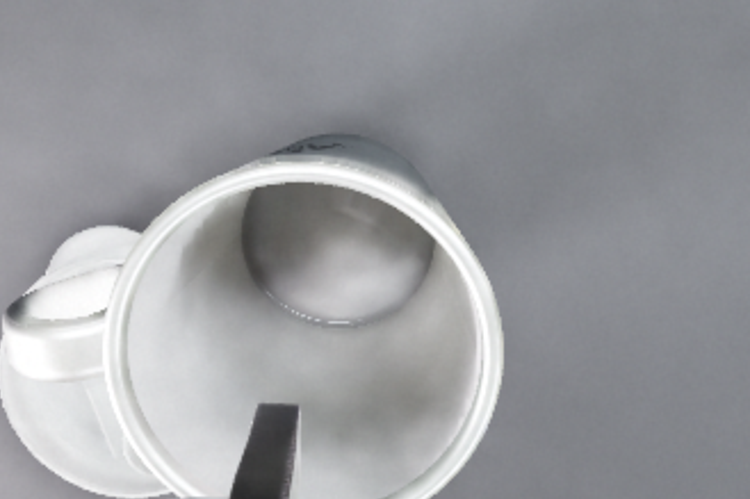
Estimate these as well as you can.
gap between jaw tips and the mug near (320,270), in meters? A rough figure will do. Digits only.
0.15
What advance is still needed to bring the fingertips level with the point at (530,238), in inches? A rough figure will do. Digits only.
6
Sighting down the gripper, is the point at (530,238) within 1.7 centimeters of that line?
No
